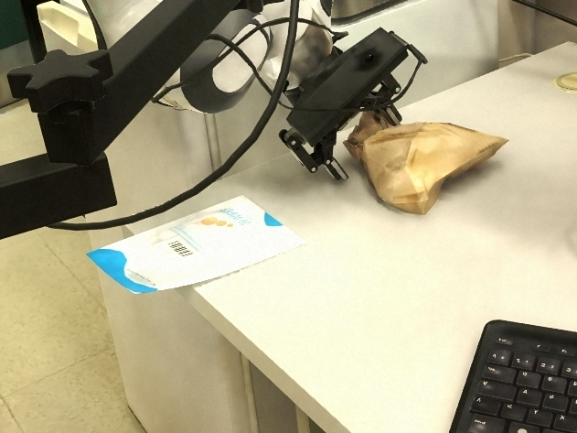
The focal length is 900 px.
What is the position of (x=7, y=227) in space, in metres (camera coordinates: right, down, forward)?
(-0.121, 0.005, 0.384)

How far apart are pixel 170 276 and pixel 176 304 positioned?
1.300ft

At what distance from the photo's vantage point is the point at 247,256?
0.95 m

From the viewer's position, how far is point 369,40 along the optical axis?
0.92 metres

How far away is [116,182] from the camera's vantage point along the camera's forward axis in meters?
1.34

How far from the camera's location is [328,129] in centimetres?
91.2

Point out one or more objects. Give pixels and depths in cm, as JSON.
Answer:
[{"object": "black keyboard", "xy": [547, 383], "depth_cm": 71.8}, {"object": "crumpled brown paper bag", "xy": [390, 154], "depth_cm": 101.8}]

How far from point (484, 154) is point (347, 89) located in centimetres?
21.8

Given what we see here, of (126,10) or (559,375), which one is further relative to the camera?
(126,10)

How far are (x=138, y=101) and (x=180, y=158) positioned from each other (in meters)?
0.69

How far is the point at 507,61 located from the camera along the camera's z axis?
57.89 inches

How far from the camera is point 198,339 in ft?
4.23

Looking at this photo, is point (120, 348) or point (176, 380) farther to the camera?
point (120, 348)

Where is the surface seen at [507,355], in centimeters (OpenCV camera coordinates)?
(17.7, 11.2, 74.8)

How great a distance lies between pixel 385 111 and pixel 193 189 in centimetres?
59.9

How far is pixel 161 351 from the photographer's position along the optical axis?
4.759ft

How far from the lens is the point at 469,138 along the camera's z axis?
40.16 inches

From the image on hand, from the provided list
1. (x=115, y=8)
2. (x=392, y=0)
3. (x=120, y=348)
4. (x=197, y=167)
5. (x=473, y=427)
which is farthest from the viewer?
(x=120, y=348)
